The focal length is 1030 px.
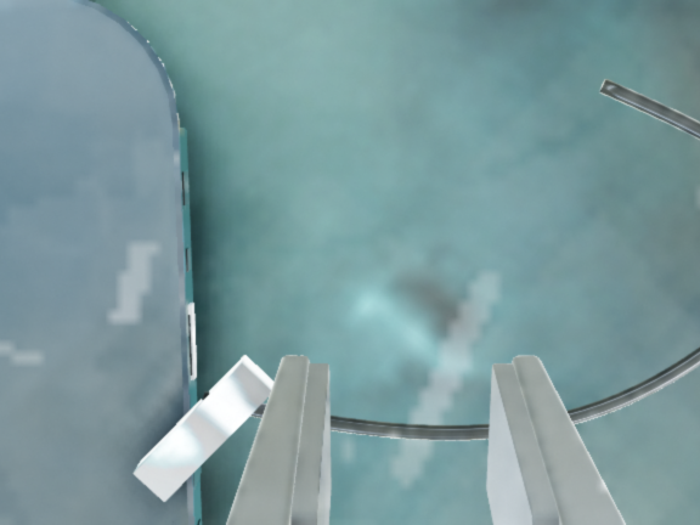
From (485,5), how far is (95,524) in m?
0.139

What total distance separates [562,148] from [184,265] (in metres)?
0.089

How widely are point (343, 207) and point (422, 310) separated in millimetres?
30

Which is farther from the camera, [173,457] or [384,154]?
[384,154]

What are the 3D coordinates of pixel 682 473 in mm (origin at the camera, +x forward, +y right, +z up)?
(241, 78, -50)

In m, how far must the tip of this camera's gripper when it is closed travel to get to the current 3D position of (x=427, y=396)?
0.080

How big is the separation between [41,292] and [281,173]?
0.059 meters

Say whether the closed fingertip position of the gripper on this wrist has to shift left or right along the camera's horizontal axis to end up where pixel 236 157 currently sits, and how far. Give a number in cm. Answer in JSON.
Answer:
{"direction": "left", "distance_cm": 3.5}

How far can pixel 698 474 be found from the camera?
0.241 m

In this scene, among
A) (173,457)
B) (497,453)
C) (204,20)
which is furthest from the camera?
(204,20)

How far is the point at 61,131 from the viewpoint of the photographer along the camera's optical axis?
0.654ft

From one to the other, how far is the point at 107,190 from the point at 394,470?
9.3 cm

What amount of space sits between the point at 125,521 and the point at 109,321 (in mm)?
41

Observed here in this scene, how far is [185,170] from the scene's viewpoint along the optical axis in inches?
8.54

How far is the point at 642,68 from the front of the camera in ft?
0.756

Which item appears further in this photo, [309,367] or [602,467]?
[602,467]

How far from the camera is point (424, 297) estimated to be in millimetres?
235

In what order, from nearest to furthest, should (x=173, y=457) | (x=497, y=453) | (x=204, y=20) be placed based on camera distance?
(x=497, y=453) → (x=173, y=457) → (x=204, y=20)

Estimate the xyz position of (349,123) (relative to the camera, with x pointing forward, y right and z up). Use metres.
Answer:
(0.230, 0.000, 0.031)

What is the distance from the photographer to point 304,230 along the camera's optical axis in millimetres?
232

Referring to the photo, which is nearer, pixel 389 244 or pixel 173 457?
pixel 173 457

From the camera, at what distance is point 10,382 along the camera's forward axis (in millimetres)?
205

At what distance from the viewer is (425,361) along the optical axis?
0.775 ft

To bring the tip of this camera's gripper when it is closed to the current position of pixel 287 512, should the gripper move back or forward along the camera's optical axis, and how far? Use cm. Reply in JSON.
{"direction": "back", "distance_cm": 4.2}

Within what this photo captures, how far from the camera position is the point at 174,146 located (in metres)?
0.201

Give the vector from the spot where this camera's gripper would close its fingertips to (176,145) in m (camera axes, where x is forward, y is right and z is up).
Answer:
(0.043, -0.043, 0.048)

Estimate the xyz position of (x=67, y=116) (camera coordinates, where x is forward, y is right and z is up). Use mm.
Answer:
(199, -55, 28)
